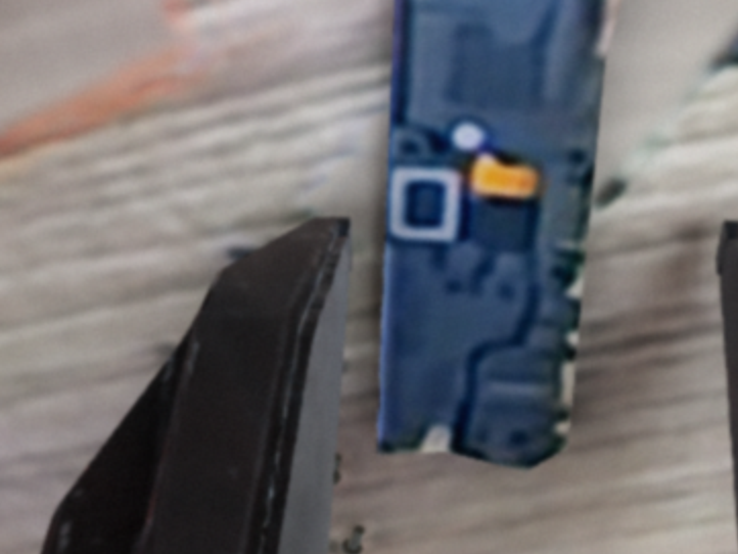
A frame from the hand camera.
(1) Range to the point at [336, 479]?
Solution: 5.8 inches
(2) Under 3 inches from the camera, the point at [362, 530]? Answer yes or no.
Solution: no
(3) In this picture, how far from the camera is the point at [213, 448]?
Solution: 3.3 inches
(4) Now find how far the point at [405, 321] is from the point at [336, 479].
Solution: 1.0 inches
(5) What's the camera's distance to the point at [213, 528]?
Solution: 3.1 inches
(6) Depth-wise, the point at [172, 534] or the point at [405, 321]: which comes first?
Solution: the point at [172, 534]
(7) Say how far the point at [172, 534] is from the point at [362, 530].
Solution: 3.0 inches
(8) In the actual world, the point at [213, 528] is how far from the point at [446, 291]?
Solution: 2.2 inches
